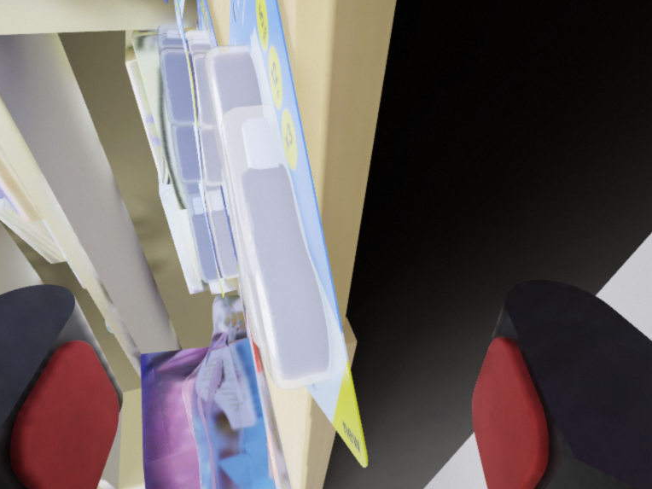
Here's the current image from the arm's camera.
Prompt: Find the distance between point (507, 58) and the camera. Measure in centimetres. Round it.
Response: approximately 12 cm

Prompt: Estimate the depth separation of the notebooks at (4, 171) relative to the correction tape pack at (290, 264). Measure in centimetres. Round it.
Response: approximately 30 cm

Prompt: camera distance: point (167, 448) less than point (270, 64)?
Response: no

